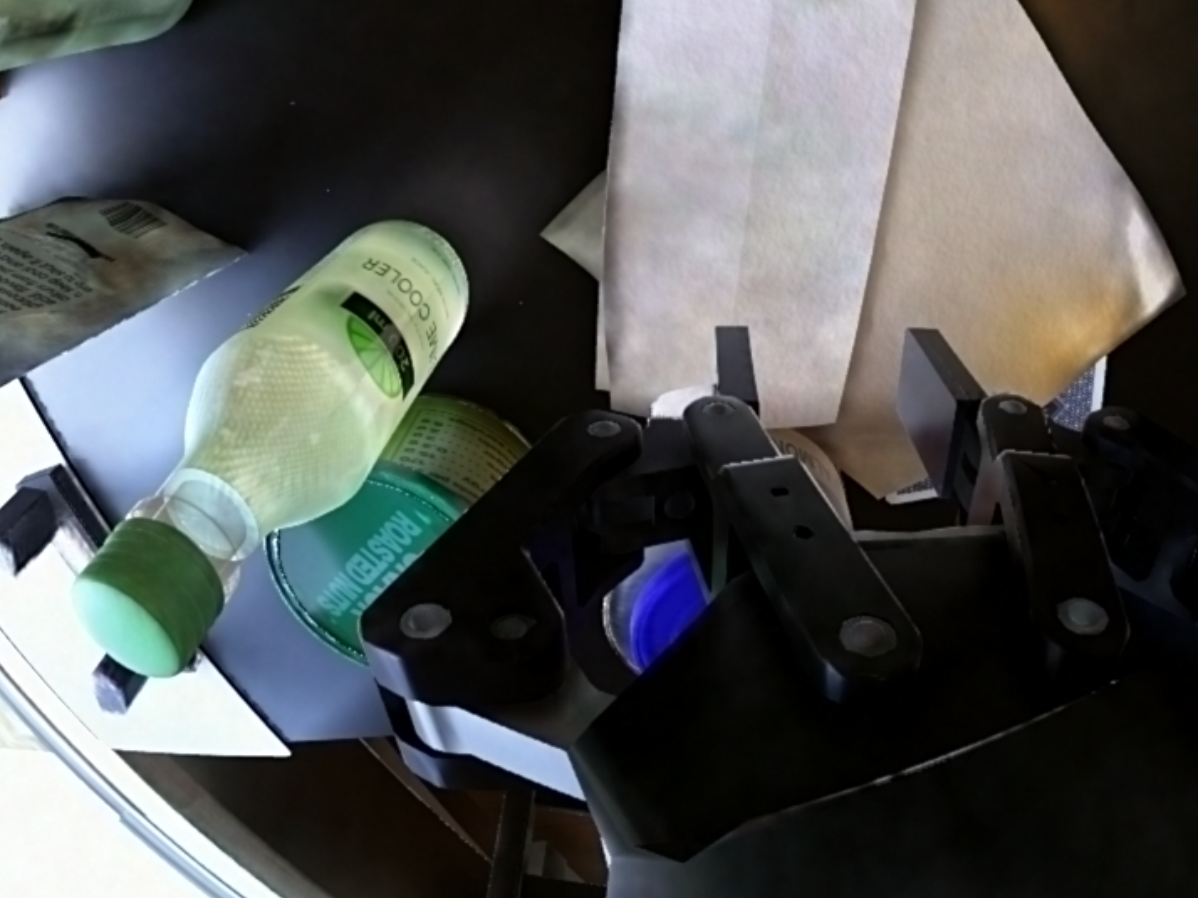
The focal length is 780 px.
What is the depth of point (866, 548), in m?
0.098
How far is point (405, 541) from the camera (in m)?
0.222
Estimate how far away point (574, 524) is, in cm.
13.0
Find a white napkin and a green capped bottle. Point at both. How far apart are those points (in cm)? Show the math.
White napkin: at (804, 133), depth ≈ 21.8 cm
Green capped bottle: at (316, 378), depth ≈ 15.6 cm
Offset across the image ≈ 13.5 cm
Depth offset = 21.8 - 15.6 = 6.2 cm
Total distance = √(offset across the image² + depth offset²) = √(13.5² + 6.2²) = 14.9 cm
